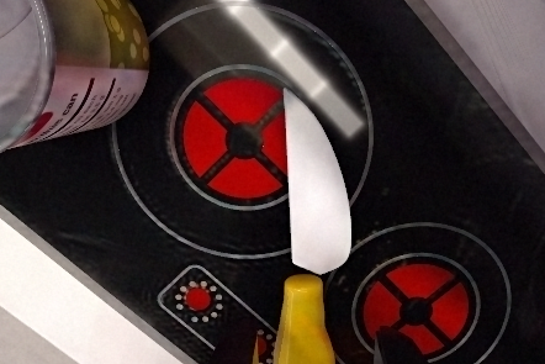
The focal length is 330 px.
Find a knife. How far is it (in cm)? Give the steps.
Location: (318, 214)
Opposite edges: (315, 115), (323, 273)
Size in pixels = √((323 − 315)² + (273 − 115)²) = 158 px
True size ≈ 6.8 cm
Distance from the camera = focal length × true size / size in pixels = 330 × 6.8 / 158 = 14.2 cm
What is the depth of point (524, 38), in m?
0.137
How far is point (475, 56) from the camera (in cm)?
13.8
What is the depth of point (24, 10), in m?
0.082
